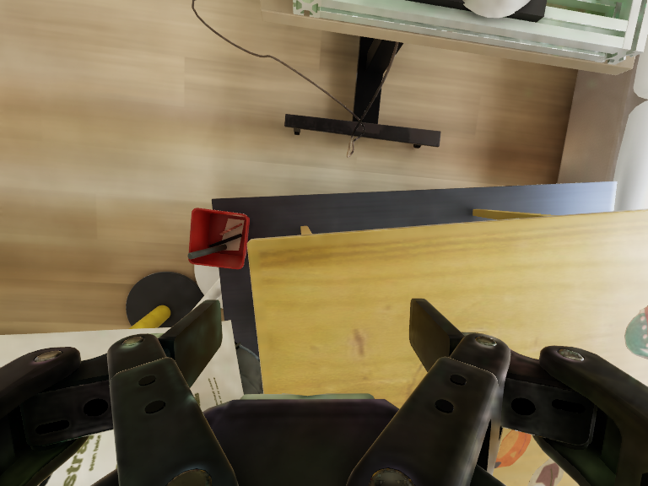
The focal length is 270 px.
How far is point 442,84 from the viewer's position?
113.3cm

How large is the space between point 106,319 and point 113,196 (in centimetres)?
52.1

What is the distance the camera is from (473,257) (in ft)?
0.78

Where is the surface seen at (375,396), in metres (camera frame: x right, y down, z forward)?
(0.048, 0.143, 0.250)

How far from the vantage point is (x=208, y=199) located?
1106 mm

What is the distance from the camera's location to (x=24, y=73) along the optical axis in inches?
38.73

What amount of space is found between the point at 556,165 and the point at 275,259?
1547mm

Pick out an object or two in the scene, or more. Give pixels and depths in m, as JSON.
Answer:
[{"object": "red tub", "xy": [200, 224], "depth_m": 0.666}]

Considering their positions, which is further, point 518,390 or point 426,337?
point 426,337

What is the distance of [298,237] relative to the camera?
222 mm

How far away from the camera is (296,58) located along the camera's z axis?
3.493ft

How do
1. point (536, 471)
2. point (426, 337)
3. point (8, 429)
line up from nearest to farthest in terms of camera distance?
1. point (8, 429)
2. point (426, 337)
3. point (536, 471)

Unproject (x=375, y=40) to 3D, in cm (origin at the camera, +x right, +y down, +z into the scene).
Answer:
(17.3, -67.4, 89.1)

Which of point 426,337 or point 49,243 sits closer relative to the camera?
point 426,337

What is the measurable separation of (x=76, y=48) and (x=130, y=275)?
872mm

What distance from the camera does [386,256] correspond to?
231mm

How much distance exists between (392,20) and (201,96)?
92.1 centimetres

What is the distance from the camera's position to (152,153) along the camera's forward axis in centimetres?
106.2
